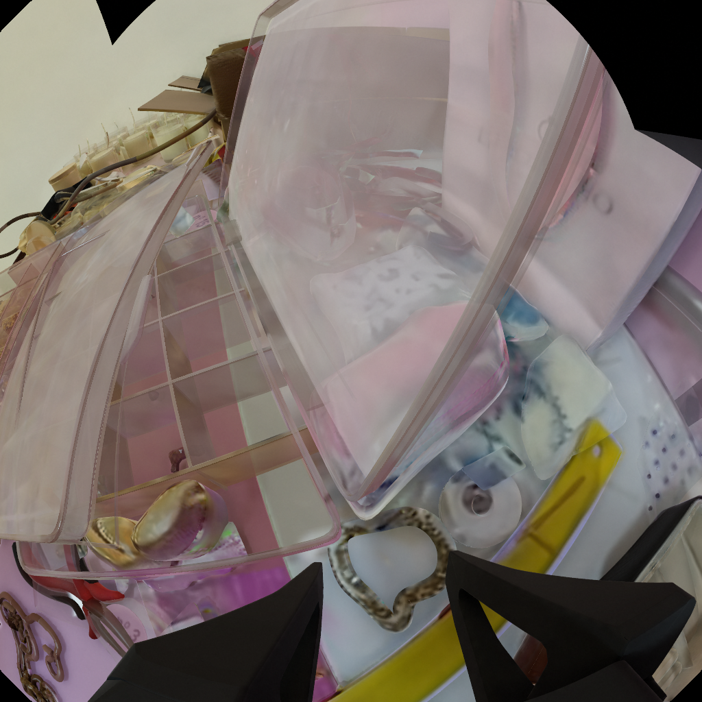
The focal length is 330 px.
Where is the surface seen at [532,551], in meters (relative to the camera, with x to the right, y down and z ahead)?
(0.085, 0.094, 0.116)

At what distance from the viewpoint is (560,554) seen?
0.113 m

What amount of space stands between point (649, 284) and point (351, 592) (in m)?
0.235

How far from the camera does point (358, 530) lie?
5.20 inches

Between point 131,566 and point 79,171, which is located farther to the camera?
point 79,171

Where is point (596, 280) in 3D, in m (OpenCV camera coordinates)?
(0.130, -0.038, 0.136)

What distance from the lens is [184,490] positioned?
10.9 centimetres

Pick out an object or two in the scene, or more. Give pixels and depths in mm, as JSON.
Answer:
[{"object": "heart-shaped bracelet", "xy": [351, 586], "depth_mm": 117}, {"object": "yellow plastic strip", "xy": [534, 540], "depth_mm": 119}, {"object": "gold jewelry", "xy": [202, 520], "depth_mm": 108}]

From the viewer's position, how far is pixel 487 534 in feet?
0.412

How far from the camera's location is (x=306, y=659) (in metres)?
0.060

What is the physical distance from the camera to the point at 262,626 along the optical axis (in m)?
0.041

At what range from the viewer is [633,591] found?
0.029 meters

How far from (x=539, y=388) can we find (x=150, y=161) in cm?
62.9

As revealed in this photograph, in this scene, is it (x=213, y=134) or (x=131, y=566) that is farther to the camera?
(x=213, y=134)

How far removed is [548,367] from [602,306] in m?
0.047

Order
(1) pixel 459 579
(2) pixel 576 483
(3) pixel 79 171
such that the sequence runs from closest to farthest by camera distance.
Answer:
(1) pixel 459 579
(2) pixel 576 483
(3) pixel 79 171

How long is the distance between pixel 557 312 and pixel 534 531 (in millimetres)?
131

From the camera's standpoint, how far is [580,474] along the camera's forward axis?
0.136m
